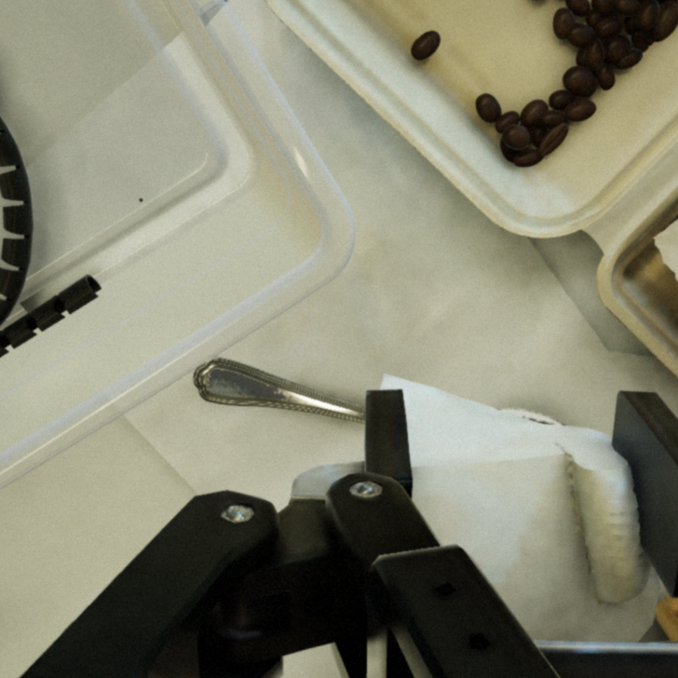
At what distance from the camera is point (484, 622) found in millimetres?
87

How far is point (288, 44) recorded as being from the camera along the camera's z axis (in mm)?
310

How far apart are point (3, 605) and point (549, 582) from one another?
29.4 cm

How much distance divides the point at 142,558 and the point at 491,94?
0.257 metres

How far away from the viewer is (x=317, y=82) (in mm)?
315

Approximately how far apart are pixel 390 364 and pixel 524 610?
190 millimetres

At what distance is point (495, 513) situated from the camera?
16.4 centimetres

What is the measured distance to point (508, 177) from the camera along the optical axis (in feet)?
1.027

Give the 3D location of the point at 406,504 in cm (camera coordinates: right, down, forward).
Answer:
(0.9, 2.3, 11.7)

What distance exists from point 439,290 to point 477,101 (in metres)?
0.075

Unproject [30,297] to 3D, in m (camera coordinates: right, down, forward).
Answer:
(-0.123, -0.016, 0.334)

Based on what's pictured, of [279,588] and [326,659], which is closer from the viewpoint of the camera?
[279,588]

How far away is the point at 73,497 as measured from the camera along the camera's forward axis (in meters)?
0.363

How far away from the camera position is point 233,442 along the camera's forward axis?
35.7 centimetres

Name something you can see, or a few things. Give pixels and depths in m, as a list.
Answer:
- coffee bean (422, 43): 0.308 m
- metal spoon (262, 390): 0.349 m
- coffee beans (562, 100): 0.316 m
- spiral plastic tube (16, 187): 0.304 m
- short black cable wrap (74, 295): 0.324 m

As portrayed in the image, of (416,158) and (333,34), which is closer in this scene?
(333,34)

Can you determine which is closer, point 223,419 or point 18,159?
point 18,159

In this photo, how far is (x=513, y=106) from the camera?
0.319m
